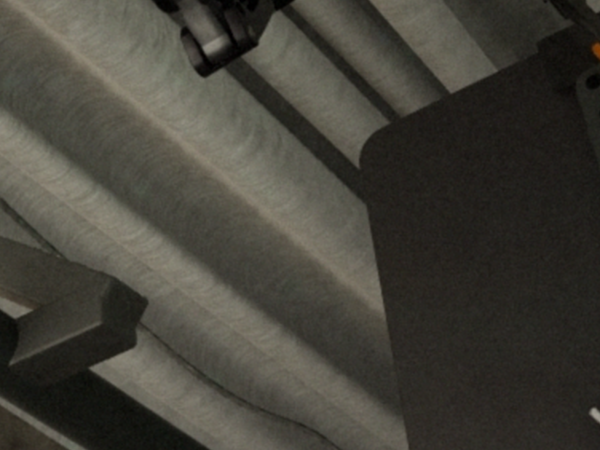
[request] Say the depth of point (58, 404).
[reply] 0.601 m.
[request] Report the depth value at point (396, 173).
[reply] 1.077 m.
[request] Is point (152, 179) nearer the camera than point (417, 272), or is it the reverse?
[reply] Point (417, 272).
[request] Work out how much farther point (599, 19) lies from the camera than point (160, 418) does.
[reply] 0.342 m.
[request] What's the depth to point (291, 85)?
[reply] 1.297 m.
